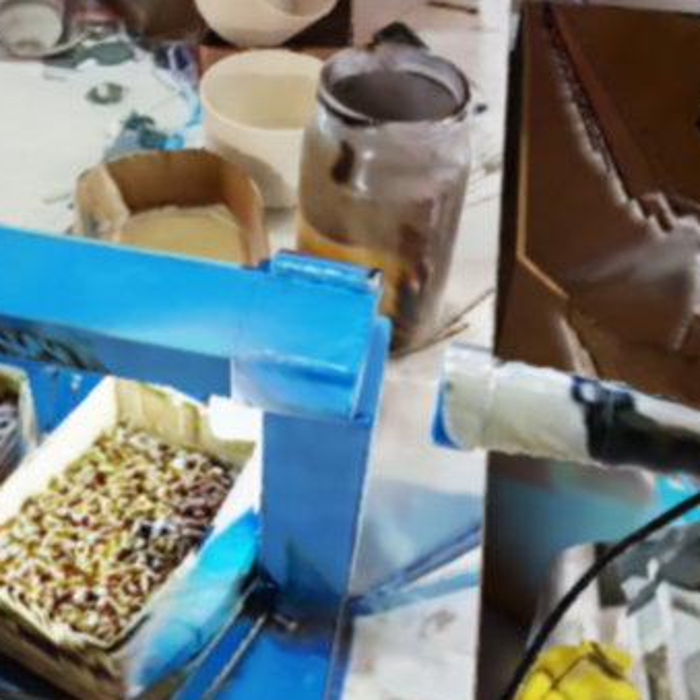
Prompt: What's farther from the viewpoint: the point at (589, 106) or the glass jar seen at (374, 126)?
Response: the point at (589, 106)

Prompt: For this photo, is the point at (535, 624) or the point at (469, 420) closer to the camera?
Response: the point at (469, 420)

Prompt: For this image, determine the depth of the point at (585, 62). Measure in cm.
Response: approx. 121.8 cm

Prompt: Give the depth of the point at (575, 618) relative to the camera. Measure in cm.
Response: approx. 84.5 cm

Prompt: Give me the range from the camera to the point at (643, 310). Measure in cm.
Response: approx. 153.2 cm

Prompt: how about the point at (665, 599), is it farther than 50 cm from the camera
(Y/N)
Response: Y

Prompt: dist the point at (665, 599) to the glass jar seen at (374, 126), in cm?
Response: approx. 52.1 cm

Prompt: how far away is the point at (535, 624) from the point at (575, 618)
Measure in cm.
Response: approx. 12.3 cm

